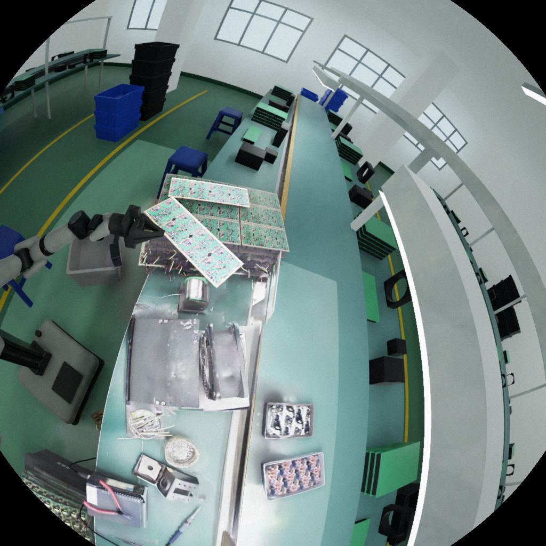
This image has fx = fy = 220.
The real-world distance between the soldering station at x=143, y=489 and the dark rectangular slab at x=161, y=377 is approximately 38 cm.
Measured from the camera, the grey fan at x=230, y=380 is 44 cm away.
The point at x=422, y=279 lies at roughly 18 cm from the camera.
